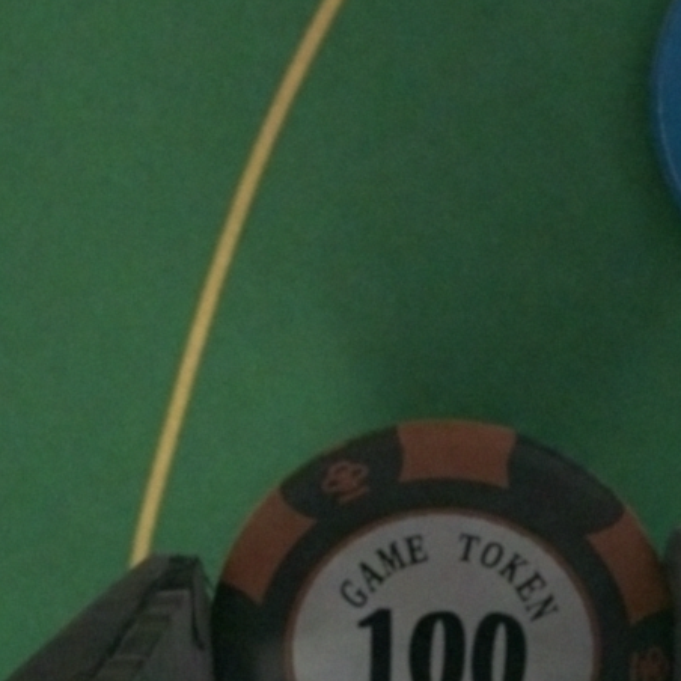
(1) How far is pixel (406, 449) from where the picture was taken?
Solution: ~87 millimeters.
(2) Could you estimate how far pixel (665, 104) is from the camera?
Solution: ~116 millimeters.
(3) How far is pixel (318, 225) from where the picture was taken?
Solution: ~126 millimeters.
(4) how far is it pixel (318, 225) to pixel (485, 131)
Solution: ~23 millimeters.
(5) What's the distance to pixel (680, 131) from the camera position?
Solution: ~117 millimeters.
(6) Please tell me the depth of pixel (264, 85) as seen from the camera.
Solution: ~123 millimeters.
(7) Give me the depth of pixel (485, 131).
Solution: ~122 millimeters.
